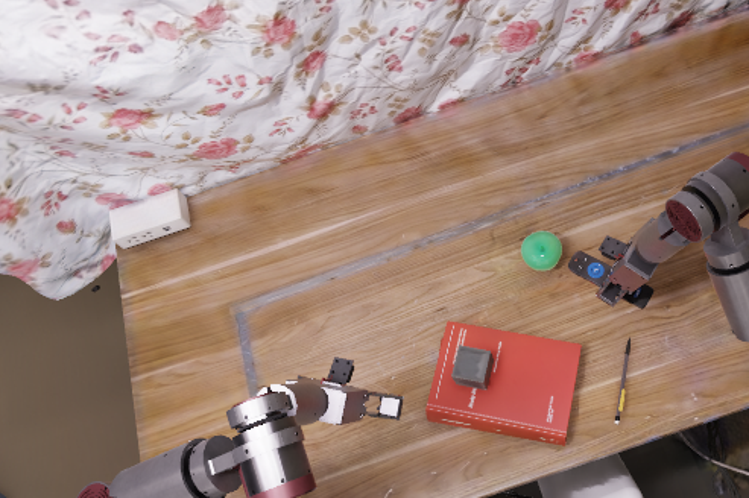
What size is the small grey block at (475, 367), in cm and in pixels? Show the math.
Real size ≈ 6.5 cm
Edges: (454, 363), (492, 371)
Size in the image = √((492 − 454)² + (371 − 363)²) = 39 px
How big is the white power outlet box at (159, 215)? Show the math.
Real size ≈ 15.0 cm
Edges: (111, 232), (188, 206)
Size in the image = √((188 − 111)² + (232 − 206)²) = 81 px
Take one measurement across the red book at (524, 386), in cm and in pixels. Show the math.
Real size ≈ 23.3 cm
Edges: (436, 370), (572, 395)
Size in the image = √((572 − 436)² + (395 − 370)²) = 138 px
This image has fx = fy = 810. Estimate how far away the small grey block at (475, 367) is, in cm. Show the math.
Depth = focal length × real size ÷ size in the image = 810 × 6.5 ÷ 39 = 135.0 cm
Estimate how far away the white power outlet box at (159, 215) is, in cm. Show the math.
Depth = focal length × real size ÷ size in the image = 810 × 15.0 ÷ 81 = 150.0 cm
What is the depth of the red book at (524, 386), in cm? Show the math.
Depth = focal length × real size ÷ size in the image = 810 × 23.3 ÷ 138 = 136.8 cm
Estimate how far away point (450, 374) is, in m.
1.38
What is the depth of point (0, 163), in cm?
134.9
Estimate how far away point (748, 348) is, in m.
1.38
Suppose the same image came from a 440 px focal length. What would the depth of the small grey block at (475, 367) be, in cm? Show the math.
Depth = focal length × real size ÷ size in the image = 440 × 6.5 ÷ 39 = 73.3 cm
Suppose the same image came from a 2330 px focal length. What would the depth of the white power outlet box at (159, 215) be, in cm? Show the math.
Depth = focal length × real size ÷ size in the image = 2330 × 15.0 ÷ 81 = 431.5 cm
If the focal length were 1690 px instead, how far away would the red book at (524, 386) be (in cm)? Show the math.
Depth = focal length × real size ÷ size in the image = 1690 × 23.3 ÷ 138 = 285.3 cm
